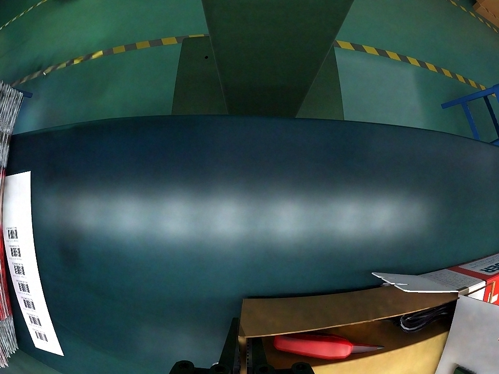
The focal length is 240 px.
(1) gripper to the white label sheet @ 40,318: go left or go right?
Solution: left
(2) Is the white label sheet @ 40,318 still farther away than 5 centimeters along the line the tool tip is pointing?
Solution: no
